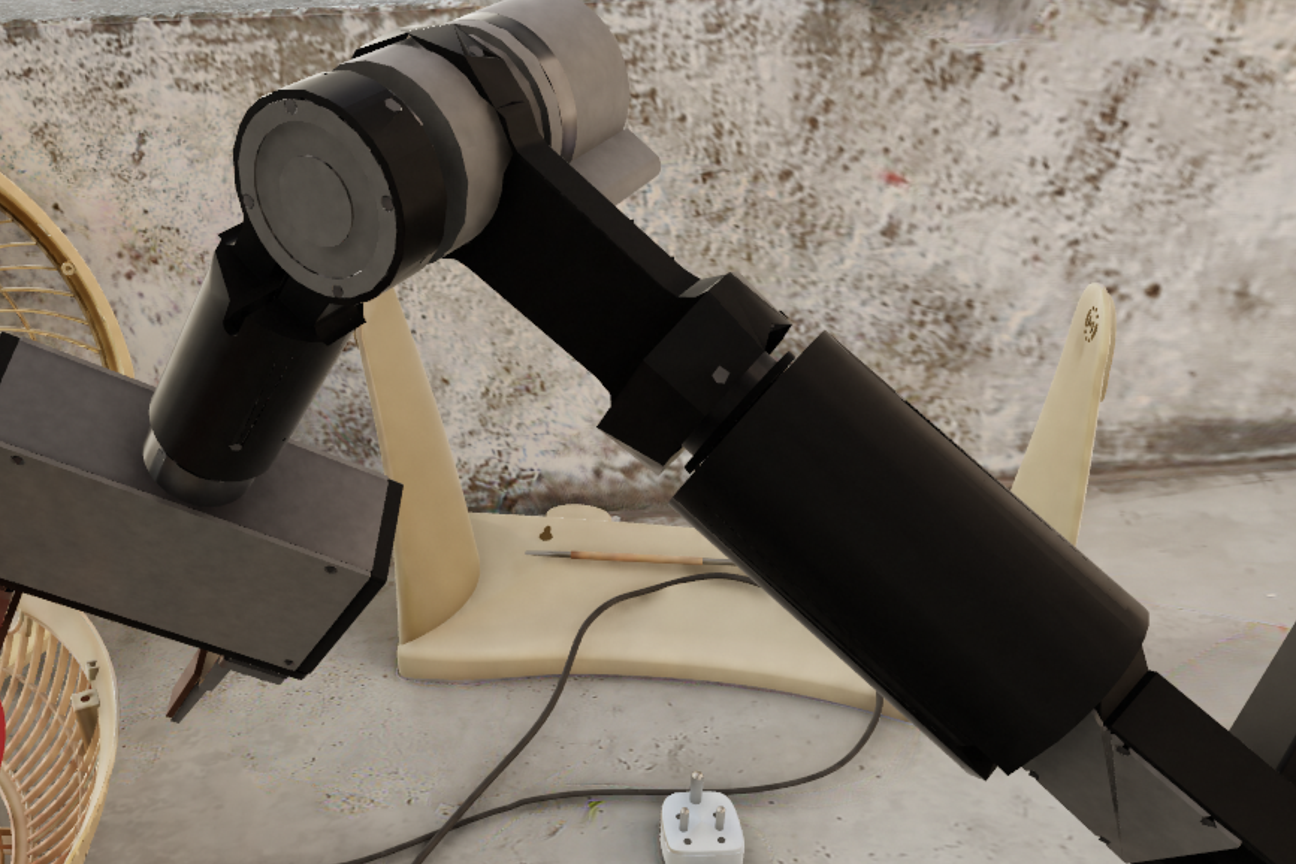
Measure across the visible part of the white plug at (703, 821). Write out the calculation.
Physical size ≈ 4.4 cm
Opposite edges: (659, 823), (738, 820)
Size in pixels = √((738 - 659)² + (823 - 820)²) = 79 px
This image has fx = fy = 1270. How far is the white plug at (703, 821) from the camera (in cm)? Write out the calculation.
Distance = focal length · physical size / size in pixels = 1270 · 4.4 / 79 = 70.7 cm
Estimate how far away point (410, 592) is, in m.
0.820
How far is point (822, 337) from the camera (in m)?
0.324
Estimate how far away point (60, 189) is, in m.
0.807
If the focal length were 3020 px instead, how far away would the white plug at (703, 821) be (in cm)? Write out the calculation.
Distance = focal length · physical size / size in pixels = 3020 · 4.4 / 79 = 168.2 cm
